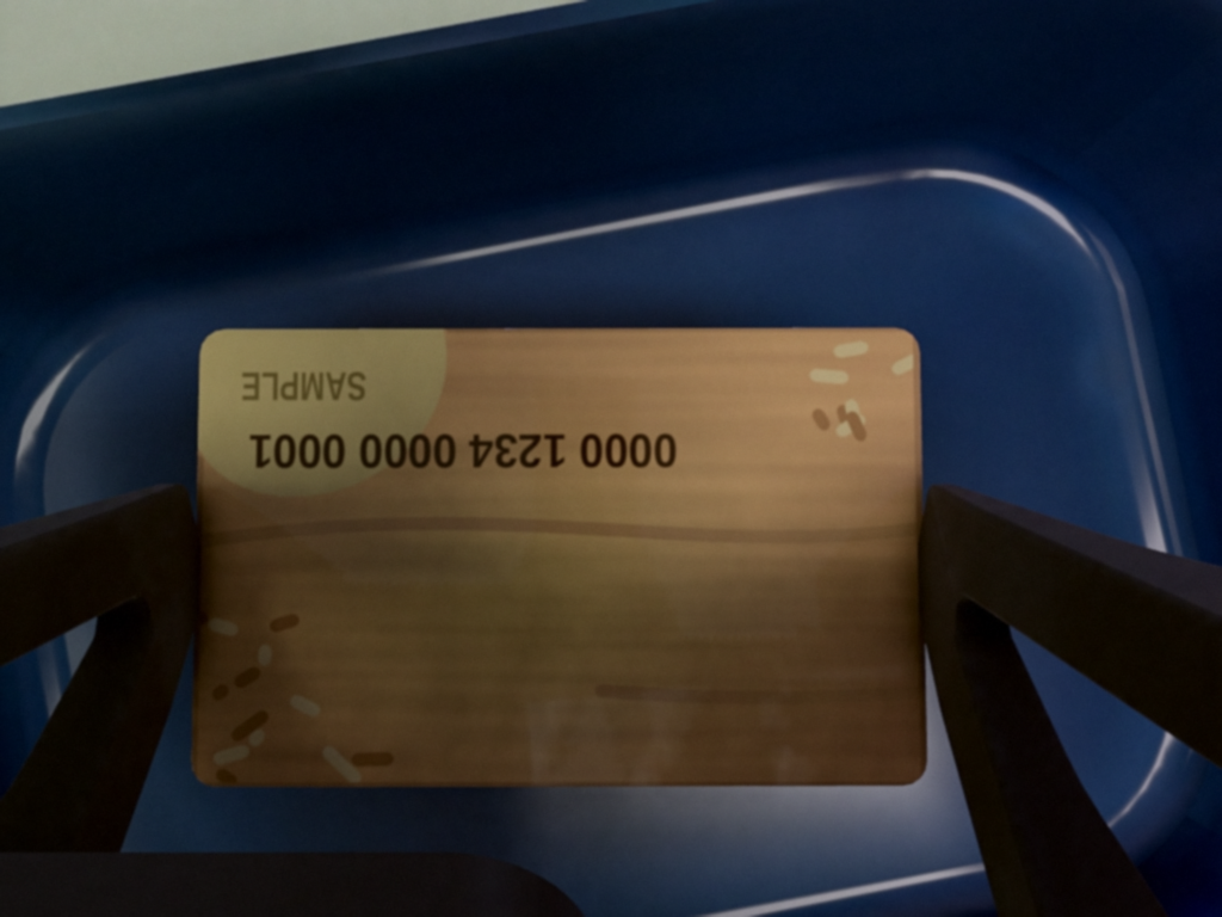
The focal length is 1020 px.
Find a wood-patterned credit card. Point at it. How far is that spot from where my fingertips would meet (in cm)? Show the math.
Where the fingertips would meet: at (558, 532), depth ≈ 12.1 cm
Wood-patterned credit card: at (473, 601), depth ≈ 12.2 cm
Ahead = object depth − fingertip depth = 12.2 − 12.1 = 0.1 cm
Right of the fingertips ≈ -1.0 cm
Down from the fingertips ≈ 0.8 cm
Straight-line distance = √(ahead² + right² + down²) = √(0.1² + (-1.0)² + 0.8²) = 1.3 cm
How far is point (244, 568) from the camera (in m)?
0.122
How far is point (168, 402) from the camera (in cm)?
20.3
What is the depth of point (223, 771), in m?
0.120
